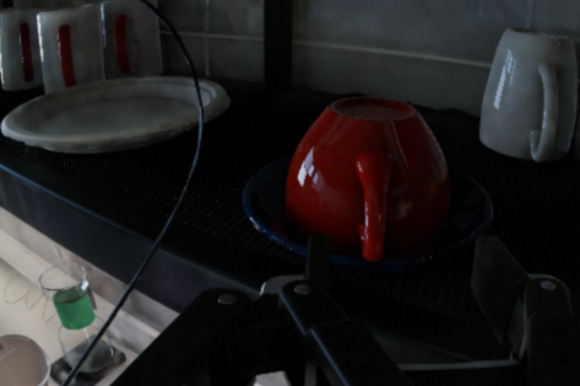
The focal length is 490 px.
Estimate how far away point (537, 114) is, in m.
0.36
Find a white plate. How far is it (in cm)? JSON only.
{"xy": [155, 110], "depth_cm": 46.7}
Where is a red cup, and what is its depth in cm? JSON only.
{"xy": [351, 162], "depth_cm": 22.6}
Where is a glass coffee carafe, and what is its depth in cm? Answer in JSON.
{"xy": [65, 294], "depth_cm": 83.3}
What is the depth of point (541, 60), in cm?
34.7
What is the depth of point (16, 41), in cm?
56.4
